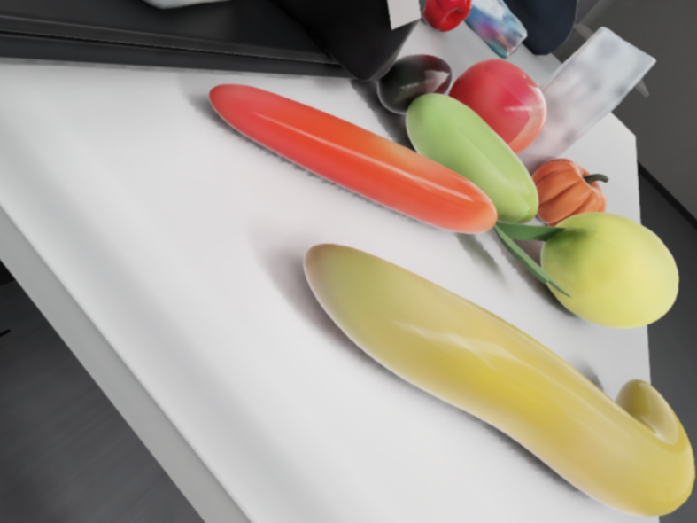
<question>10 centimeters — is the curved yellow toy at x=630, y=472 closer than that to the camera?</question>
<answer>No.</answer>
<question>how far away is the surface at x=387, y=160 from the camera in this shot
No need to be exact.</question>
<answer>19 centimeters.</answer>
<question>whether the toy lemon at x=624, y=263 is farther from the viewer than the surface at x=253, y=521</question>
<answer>Yes.</answer>
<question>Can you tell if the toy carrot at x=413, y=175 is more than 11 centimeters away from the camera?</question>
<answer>Yes.</answer>
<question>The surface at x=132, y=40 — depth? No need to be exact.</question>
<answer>15 centimeters.</answer>
